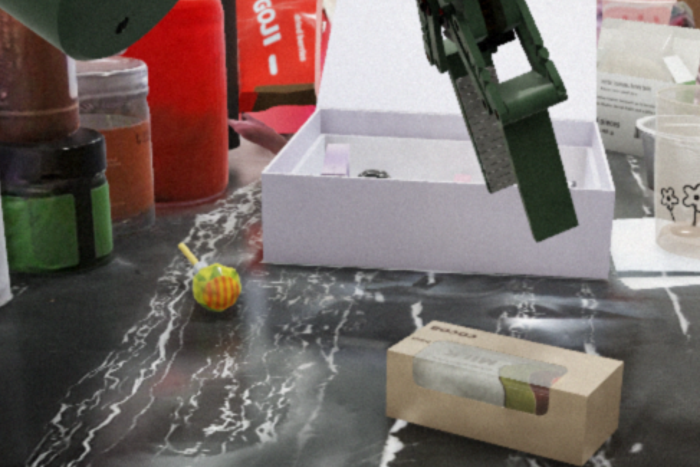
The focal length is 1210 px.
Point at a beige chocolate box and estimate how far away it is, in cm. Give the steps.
Pixel: (453, 368)
Edge pixels: (386, 367), (617, 417)
Span in the image = sqrt((617 - 386)^2 + (417 - 367)^2) = 236 px
Physical span ≈ 11.0 cm
Depth = focal length * physical span / span in the image = 1210 * 11.0 / 236 = 56.4 cm
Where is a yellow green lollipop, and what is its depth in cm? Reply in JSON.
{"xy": [222, 288], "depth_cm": 68.0}
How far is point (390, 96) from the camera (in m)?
0.982
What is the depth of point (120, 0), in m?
0.274
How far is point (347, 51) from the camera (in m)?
1.009
